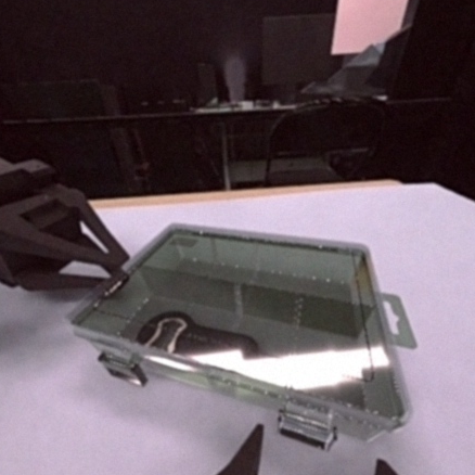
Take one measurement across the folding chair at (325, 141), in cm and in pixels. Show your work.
True size ≈ 44.9 cm
Edge pixels: (267, 145), (380, 138)
Size in the image = √((380 − 267)² + (145 − 138)²) = 113 px
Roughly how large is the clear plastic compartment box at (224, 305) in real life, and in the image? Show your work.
True size ≈ 19.7 cm
Edge pixels: (118, 268), (402, 367)
Size in the image = √((402 − 118)² + (367 − 268)²) = 301 px
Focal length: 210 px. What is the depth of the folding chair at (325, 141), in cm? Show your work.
Depth = focal length × true size / size in the image = 210 × 44.9 / 113 = 83.4 cm
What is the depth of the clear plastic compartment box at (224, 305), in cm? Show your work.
Depth = focal length × true size / size in the image = 210 × 19.7 / 301 = 13.7 cm
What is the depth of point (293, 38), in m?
1.334
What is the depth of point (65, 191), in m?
0.181
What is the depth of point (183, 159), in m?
1.609
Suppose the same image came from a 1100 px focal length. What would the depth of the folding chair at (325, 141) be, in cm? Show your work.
Depth = focal length × true size / size in the image = 1100 × 44.9 / 113 = 437.1 cm
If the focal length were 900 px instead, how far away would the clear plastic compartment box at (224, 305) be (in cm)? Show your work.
Depth = focal length × true size / size in the image = 900 × 19.7 / 301 = 58.9 cm
